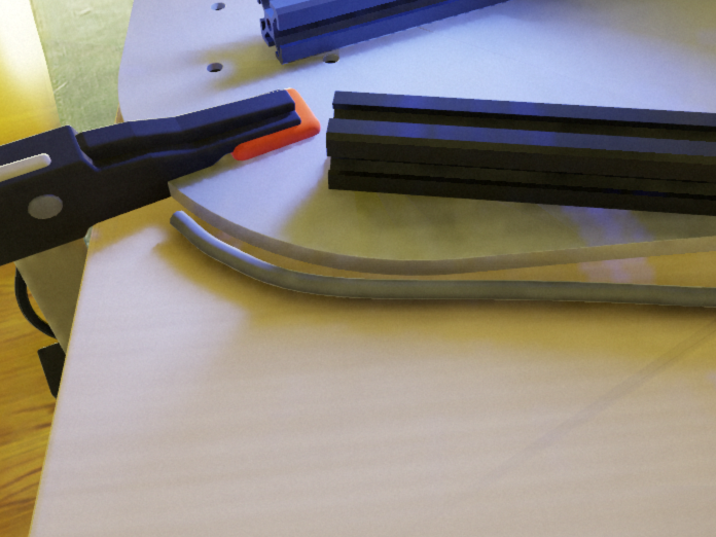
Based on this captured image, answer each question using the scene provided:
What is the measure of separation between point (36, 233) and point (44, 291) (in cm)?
2.7

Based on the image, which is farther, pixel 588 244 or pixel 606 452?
pixel 588 244

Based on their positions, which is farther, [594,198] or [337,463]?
[594,198]

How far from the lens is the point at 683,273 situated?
0.563 feet

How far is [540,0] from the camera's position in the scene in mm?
245

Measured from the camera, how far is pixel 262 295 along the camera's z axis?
6.62 inches

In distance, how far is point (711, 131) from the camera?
169 millimetres

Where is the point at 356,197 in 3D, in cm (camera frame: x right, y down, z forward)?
(0.0, -1.9, 18.1)

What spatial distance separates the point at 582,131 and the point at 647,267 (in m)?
0.039

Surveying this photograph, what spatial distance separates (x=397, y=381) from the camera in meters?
0.153

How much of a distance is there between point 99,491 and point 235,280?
2.30 inches

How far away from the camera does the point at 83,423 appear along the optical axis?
0.481 feet

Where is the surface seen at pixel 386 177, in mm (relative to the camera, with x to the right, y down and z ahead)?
(7, -24, 176)

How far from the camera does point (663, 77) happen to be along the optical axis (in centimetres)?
21.4

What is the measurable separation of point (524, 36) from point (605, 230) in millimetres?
91

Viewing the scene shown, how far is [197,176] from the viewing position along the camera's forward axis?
0.187 m

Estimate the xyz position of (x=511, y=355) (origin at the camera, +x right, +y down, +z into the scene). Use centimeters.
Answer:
(3.6, 2.0, 15.7)

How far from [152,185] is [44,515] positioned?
0.088 metres

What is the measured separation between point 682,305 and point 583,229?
3.0 cm

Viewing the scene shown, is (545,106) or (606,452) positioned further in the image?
(545,106)

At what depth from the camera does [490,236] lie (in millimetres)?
172
